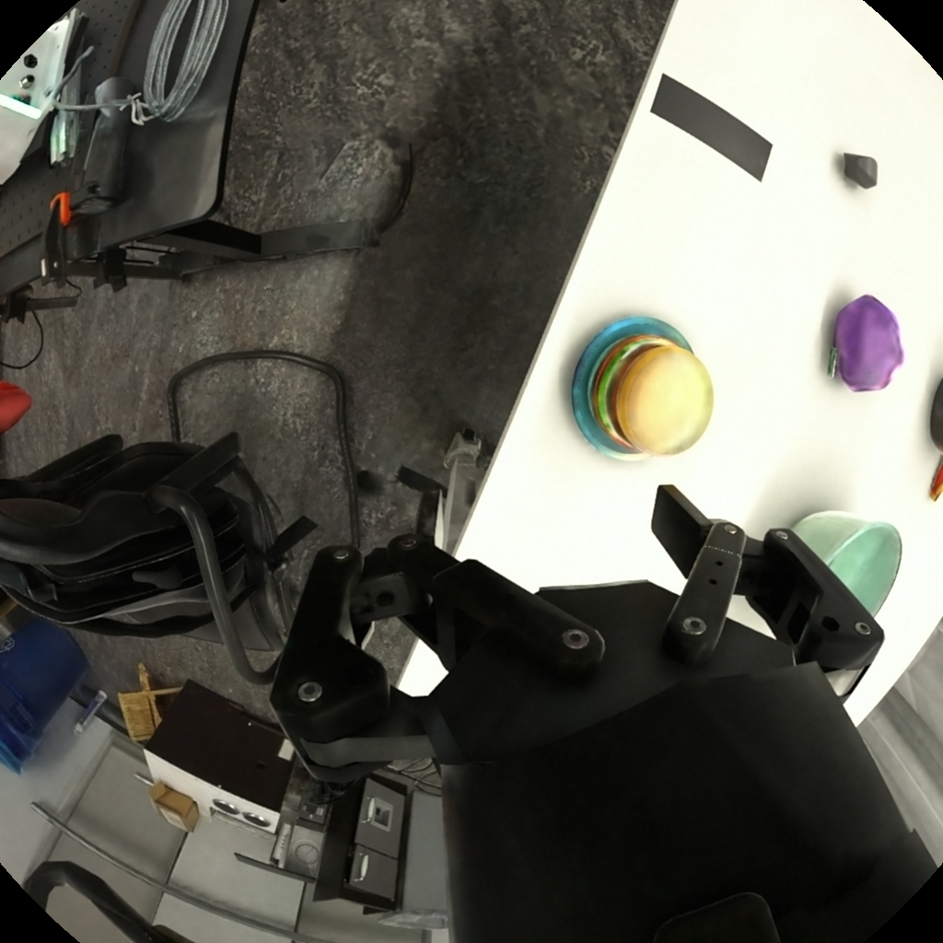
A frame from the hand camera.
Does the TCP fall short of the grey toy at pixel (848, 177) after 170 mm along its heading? No.
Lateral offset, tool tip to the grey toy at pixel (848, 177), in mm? 309 mm right.
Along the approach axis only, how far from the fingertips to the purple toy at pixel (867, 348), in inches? Roughly 3.2 in.
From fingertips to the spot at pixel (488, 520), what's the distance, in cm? Roughly 14.6 cm.
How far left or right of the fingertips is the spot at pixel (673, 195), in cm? 11.3 cm right.
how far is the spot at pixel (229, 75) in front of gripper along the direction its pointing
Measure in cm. Roughly 17.7 cm.
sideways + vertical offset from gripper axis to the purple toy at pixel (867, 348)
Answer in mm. 283 mm right, 83 mm up.
